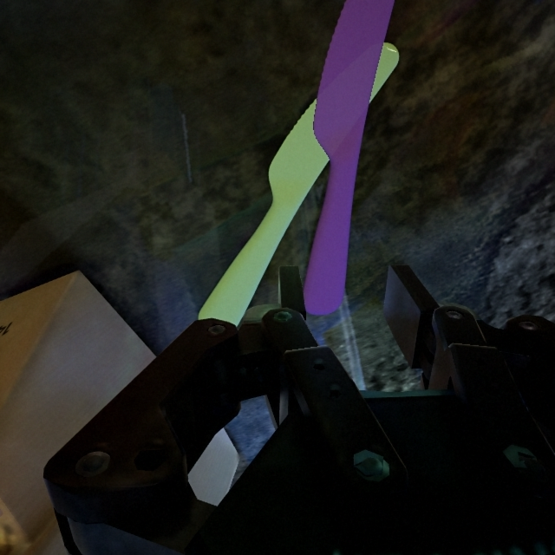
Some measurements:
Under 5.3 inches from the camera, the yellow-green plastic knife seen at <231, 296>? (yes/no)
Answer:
no
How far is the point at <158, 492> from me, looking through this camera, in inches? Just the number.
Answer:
3.0
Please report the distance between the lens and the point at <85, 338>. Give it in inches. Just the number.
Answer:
8.7
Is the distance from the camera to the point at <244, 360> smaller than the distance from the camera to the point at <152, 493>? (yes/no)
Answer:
no
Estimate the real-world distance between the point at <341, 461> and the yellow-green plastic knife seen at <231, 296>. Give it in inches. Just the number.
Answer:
6.9
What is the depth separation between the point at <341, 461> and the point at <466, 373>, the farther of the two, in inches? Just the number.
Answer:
0.8
